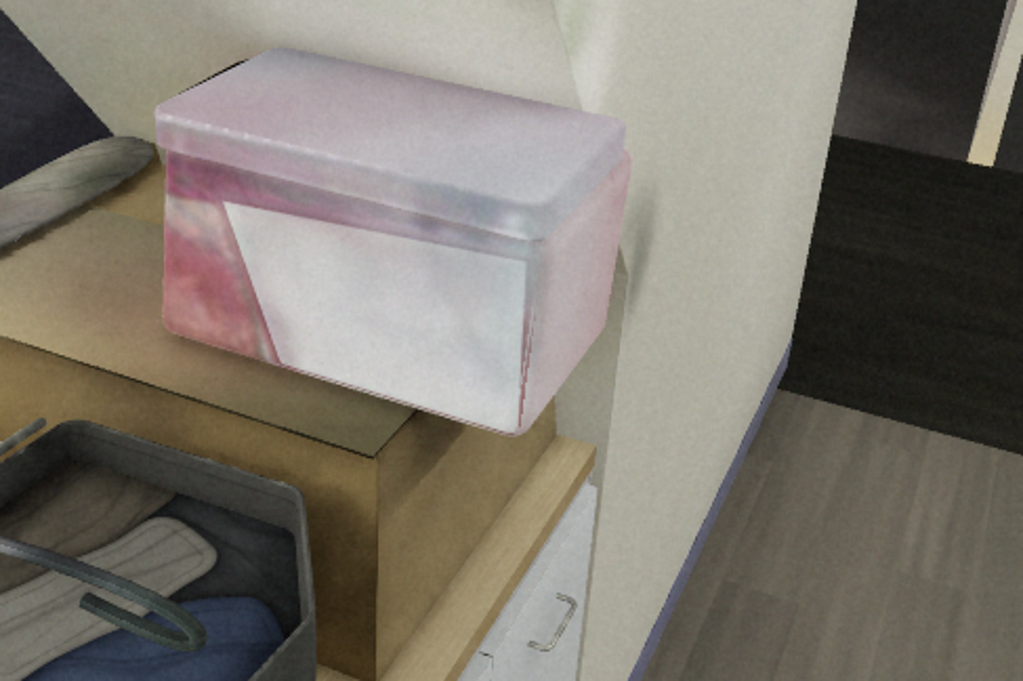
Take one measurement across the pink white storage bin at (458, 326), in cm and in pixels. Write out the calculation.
Physical size ~ 48.5 cm
Edge pixels: (164, 295), (611, 293)
Size in the image = sqrt((611 - 164)**2 + (295 - 293)**2) = 447 px
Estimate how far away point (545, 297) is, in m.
1.209
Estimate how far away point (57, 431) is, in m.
1.305
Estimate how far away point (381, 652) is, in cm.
142.1
